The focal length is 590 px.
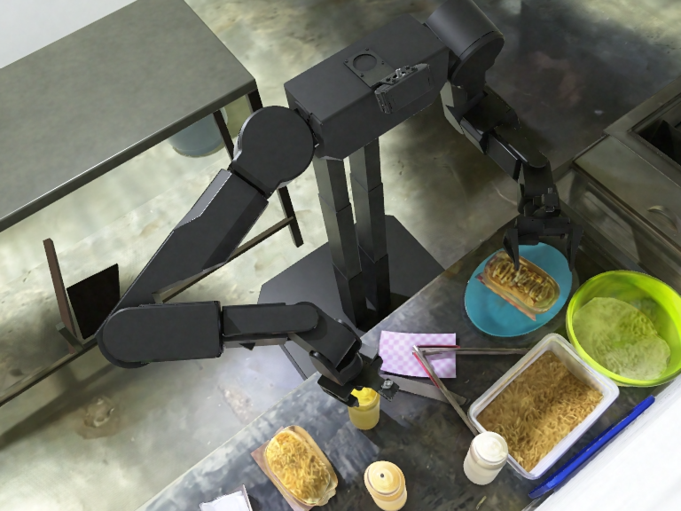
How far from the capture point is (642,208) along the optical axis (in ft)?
4.37

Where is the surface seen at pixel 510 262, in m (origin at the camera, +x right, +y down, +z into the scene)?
(0.387, 0.015, 1.351)

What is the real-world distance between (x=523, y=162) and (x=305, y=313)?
2.030 feet

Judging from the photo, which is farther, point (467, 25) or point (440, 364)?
point (440, 364)

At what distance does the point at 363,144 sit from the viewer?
3.376 ft

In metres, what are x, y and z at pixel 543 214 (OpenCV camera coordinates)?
(0.399, -0.081, 1.167)

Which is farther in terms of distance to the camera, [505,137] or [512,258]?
[505,137]

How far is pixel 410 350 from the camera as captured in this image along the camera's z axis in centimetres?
132.3

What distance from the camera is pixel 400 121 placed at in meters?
1.05

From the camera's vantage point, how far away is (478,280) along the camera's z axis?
4.522 feet

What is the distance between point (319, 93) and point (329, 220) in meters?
0.55

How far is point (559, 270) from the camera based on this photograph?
1371 mm

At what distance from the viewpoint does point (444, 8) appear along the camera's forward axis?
1.02 metres

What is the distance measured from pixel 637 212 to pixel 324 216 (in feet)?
2.39

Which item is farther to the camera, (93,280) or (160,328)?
(93,280)

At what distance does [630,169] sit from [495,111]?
0.36 m

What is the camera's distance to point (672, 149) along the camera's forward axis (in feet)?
5.05
